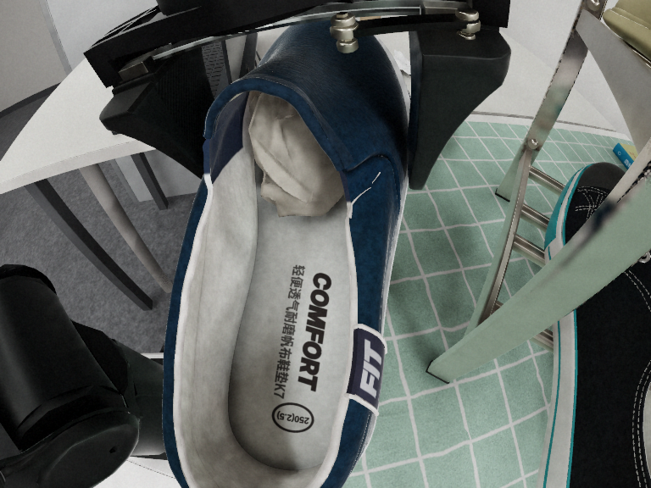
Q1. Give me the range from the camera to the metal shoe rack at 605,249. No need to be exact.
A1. Roughly 6 cm.

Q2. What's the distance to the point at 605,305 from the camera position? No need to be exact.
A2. Roughly 11 cm.

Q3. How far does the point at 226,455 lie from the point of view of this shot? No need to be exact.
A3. Roughly 9 cm.

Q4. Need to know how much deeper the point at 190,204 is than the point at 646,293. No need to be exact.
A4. Roughly 121 cm.

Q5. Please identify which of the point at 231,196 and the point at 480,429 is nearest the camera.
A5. The point at 231,196.

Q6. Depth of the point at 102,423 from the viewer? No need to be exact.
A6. Roughly 8 cm.

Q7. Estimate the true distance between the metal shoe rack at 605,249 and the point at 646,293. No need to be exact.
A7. Roughly 8 cm.

